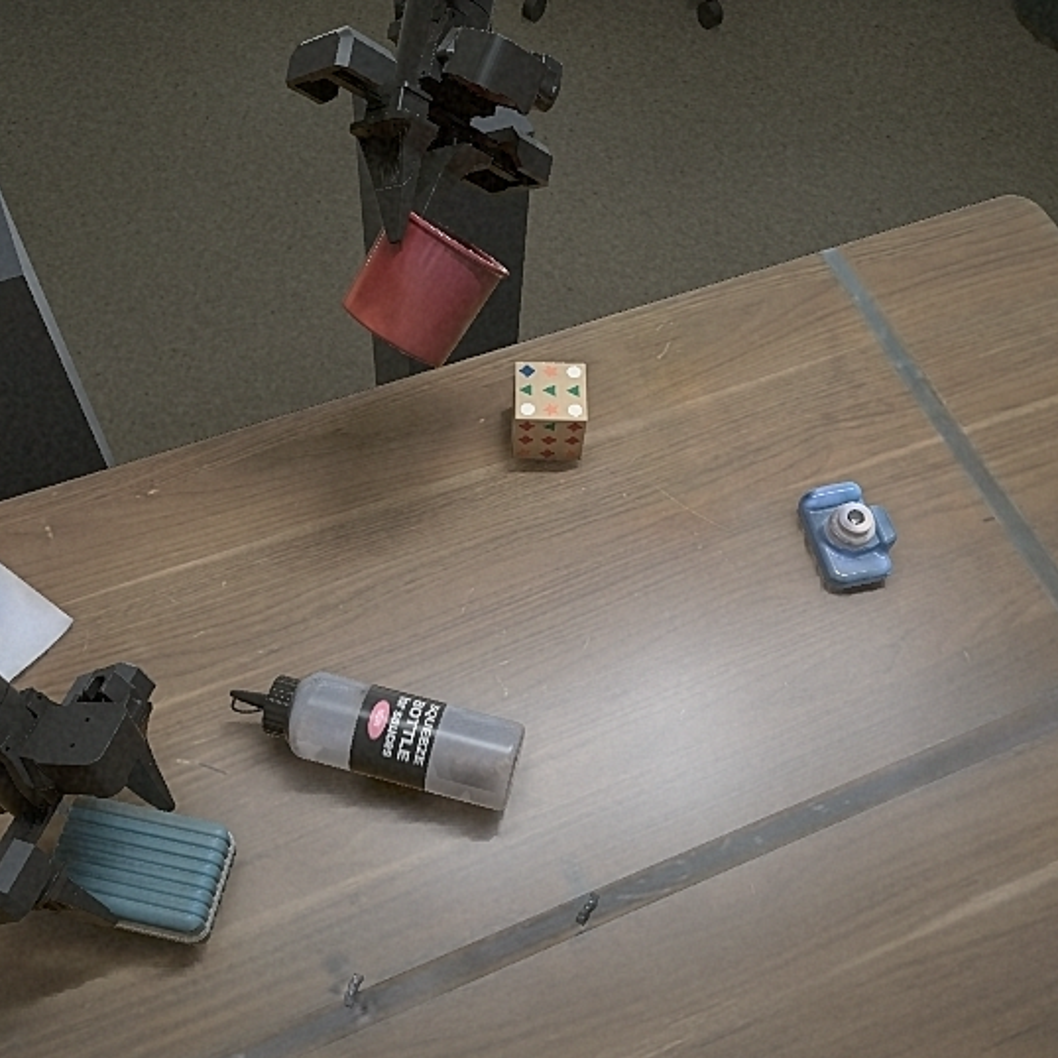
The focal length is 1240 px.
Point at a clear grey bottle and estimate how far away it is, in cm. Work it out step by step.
Pixel: (366, 740)
Endpoints: (287, 707), (516, 768)
Apparent size = √((516 − 287)² + (768 − 707)²) = 237 px
Physical size ≈ 16.3 cm
Distance = focal length × physical size ÷ apparent size = 1240 × 16.3 ÷ 237 = 85.3 cm
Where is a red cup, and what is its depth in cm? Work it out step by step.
Pixel: (386, 292)
Endpoints: (367, 252), (471, 322)
Apparent size = √((471 − 367)² + (322 − 252)²) = 125 px
Physical size ≈ 8.2 cm
Distance = focal length × physical size ÷ apparent size = 1240 × 8.2 ÷ 125 = 81.3 cm
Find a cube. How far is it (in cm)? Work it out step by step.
Pixel: (555, 431)
Endpoints: (549, 361), (549, 459)
Apparent size = 459 − 361 = 98 px
Physical size ≈ 7.9 cm
Distance = focal length × physical size ÷ apparent size = 1240 × 7.9 ÷ 98 = 100.0 cm
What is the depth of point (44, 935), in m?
0.83
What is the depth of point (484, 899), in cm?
84.6
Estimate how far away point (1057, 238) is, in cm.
114.7
